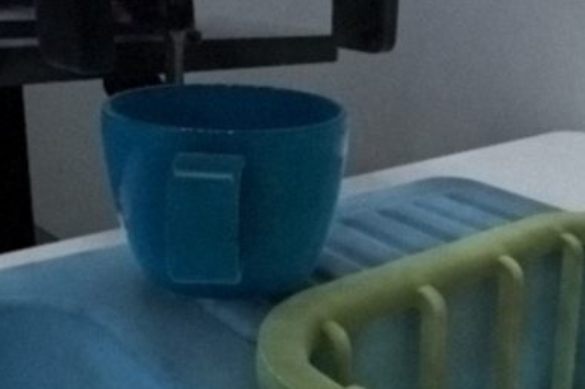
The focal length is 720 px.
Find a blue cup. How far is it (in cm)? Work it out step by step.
Pixel: (270, 197)
Opposite edges: (112, 191), (339, 191)
Span in the image = 339 - 112 = 227 px
Real span ≈ 5.1 cm
Depth = focal length × real span / span in the image = 720 × 5.1 / 227 = 16.2 cm
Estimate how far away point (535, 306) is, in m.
0.225
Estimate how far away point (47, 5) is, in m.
0.148
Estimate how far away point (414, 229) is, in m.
0.224
